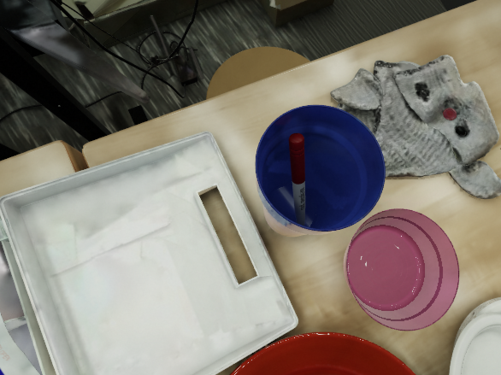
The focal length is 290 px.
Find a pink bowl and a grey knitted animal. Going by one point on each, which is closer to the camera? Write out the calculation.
Pink bowl: at (386, 263), depth: about 33.1 cm
Grey knitted animal: at (427, 110), depth: about 37.2 cm
Compare the depths: 33.1 < 37.2
Answer: pink bowl
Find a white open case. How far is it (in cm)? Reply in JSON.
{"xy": [95, 325], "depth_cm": 28.0}
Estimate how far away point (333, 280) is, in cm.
32.6
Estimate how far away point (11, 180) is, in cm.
31.0
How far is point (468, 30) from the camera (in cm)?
41.4
